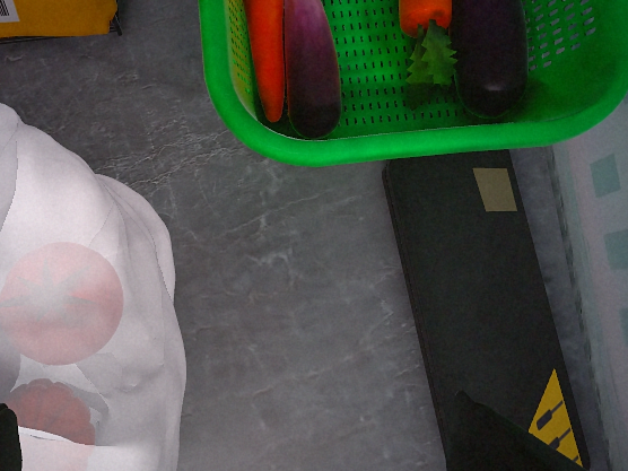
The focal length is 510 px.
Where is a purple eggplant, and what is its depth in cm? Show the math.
Position in the image: (302, 60)
Edge pixels: (285, 70), (338, 67)
Apparent size = sqrt((338 - 285)**2 + (70 - 67)**2) = 53 px
True size ~ 3.8 cm
Distance = focal length * true size / apparent size = 510 * 3.8 / 53 = 36.6 cm
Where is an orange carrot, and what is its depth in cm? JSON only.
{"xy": [260, 41], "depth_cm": 38.1}
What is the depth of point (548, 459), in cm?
7.0
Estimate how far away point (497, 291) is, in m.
0.365
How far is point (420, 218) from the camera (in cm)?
37.1
